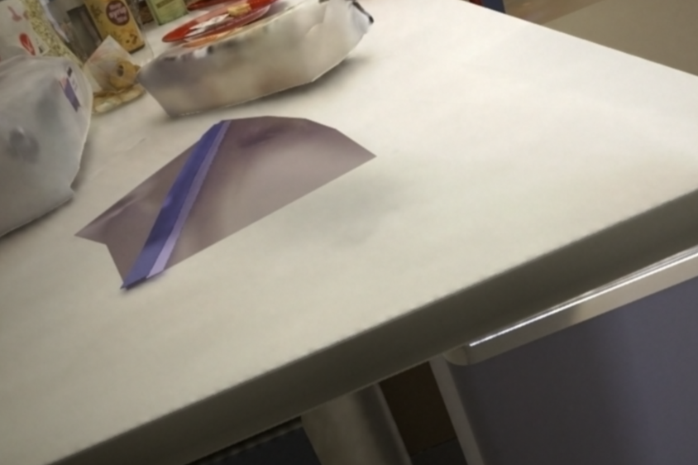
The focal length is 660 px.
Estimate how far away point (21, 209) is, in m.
0.58
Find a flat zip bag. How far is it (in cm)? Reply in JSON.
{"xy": [224, 167], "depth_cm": 53.2}
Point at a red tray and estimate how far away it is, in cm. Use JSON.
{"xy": [208, 0], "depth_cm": 182.1}
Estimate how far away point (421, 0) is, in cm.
86.6
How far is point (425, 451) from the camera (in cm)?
122.0
